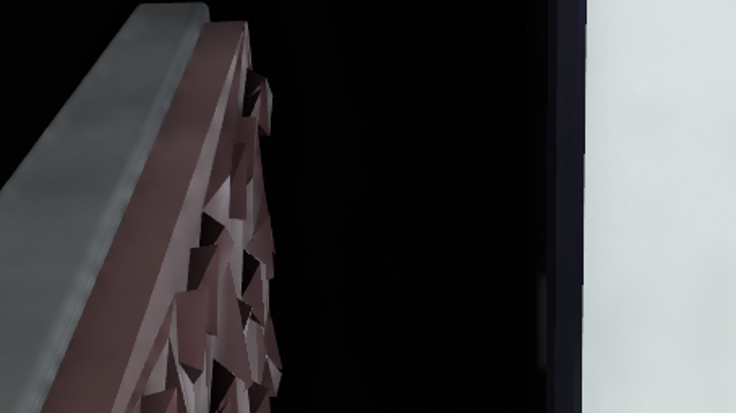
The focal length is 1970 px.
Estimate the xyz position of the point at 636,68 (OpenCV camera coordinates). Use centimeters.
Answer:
(1.5, -0.8, 11.3)

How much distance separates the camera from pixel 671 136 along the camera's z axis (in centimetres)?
11.5

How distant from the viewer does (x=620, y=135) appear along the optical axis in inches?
4.51

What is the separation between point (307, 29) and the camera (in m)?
0.111

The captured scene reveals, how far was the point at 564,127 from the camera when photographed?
0.087m

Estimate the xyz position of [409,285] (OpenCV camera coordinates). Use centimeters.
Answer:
(0.2, 0.5, 11.5)

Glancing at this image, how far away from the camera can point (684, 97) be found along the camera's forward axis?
0.114 meters

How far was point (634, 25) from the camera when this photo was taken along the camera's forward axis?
0.113m

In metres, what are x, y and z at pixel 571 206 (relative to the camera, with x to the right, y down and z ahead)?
(0.009, 0.000, 0.088)

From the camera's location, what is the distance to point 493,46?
0.363ft

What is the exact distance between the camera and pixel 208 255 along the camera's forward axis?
0.233 feet

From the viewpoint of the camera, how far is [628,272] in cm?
11.7

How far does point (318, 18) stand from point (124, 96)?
3.1 cm

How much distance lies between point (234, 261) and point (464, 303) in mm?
33
